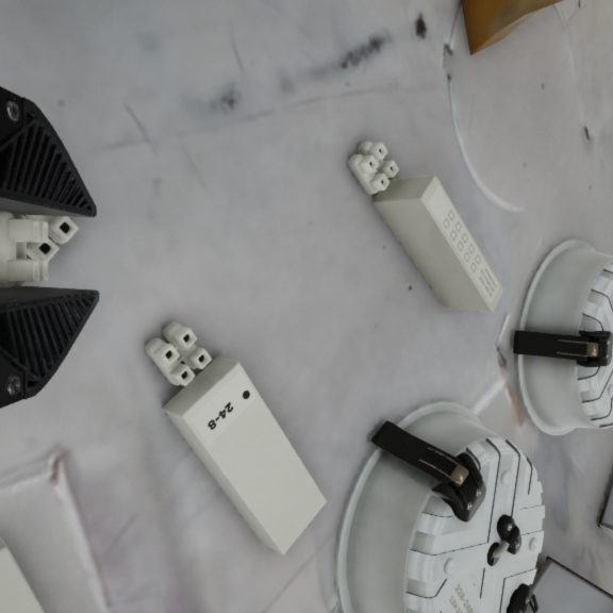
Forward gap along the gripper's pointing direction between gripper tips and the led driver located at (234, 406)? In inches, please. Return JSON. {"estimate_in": 3.0}
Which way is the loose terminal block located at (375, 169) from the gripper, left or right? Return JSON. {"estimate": "right"}
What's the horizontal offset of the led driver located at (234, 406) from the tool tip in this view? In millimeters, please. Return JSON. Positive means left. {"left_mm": -41}
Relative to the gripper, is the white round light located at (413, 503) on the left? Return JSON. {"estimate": false}
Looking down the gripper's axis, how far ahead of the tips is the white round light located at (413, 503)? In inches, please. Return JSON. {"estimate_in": 5.6}
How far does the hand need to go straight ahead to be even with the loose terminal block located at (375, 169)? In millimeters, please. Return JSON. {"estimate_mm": 141}
